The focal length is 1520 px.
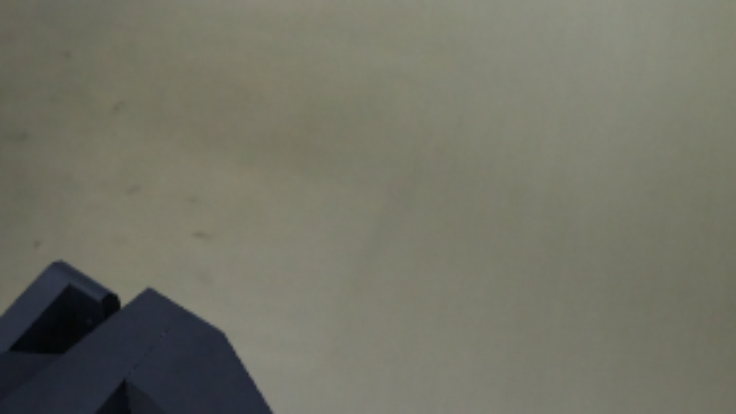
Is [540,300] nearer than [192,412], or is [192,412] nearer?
[192,412]

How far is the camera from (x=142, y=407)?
271 millimetres

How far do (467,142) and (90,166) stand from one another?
11.4 centimetres

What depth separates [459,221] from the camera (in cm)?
44.4

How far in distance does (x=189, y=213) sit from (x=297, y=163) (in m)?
0.037

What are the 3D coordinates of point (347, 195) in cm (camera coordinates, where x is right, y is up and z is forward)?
(-0.6, 0.3, 44.8)

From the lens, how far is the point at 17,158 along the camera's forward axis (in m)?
0.453

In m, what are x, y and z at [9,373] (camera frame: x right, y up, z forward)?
(-0.064, -0.030, 0.269)

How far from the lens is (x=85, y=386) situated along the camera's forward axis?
269 millimetres

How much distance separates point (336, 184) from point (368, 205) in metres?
0.012

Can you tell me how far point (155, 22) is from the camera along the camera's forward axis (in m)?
0.489

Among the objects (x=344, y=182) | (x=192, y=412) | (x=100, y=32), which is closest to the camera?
(x=192, y=412)

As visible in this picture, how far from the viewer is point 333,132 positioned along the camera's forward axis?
46.3 centimetres

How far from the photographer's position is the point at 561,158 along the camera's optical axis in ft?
1.507

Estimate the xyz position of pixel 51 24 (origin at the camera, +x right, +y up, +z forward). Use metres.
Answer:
(-0.103, 0.059, 0.486)

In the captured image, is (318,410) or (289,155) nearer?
(318,410)

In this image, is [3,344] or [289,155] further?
[289,155]

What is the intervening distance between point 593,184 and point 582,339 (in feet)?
0.179

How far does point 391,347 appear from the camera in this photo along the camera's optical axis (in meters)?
0.417

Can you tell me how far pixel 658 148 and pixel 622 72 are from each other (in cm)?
3.2

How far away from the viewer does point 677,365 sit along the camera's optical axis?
41.7cm

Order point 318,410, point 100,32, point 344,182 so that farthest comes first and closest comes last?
1. point 100,32
2. point 344,182
3. point 318,410

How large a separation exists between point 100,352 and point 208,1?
240 millimetres
